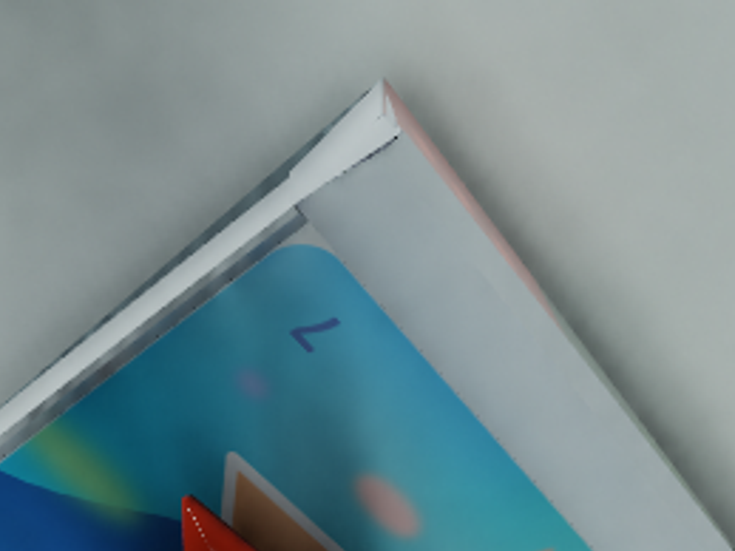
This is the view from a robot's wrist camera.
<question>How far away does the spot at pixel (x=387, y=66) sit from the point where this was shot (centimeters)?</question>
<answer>Approximately 12.1 cm.</answer>
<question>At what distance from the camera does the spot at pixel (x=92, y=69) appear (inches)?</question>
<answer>Approximately 4.6 in.</answer>
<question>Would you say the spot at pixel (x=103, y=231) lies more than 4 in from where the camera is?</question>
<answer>Yes.</answer>
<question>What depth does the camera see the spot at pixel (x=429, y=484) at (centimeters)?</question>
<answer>Approximately 11.4 cm.</answer>
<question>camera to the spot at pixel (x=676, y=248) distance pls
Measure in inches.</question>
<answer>Approximately 5.3 in.</answer>
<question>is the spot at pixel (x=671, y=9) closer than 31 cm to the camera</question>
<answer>Yes.</answer>
